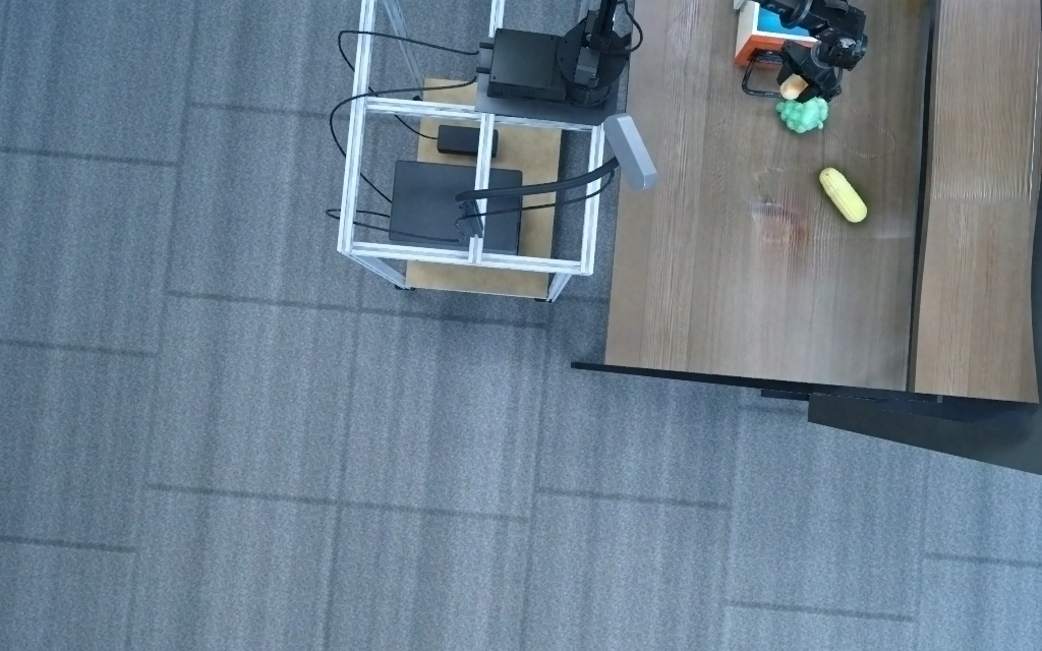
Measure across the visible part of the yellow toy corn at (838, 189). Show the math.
True size ~ 9.7 cm
Edge pixels: (824, 169), (861, 220)
Size in the image = sqrt((861 - 824)**2 + (220 - 169)**2) = 63 px
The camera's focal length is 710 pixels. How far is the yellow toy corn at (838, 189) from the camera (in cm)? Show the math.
Distance from the camera = focal length * true size / size in the image = 710 * 9.7 / 63 = 109.3 cm
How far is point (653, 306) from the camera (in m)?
1.127
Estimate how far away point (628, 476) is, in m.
1.830
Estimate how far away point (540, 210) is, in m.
1.685
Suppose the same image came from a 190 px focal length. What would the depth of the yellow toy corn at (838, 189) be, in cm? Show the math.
Distance from the camera = focal length * true size / size in the image = 190 * 9.7 / 63 = 29.3 cm
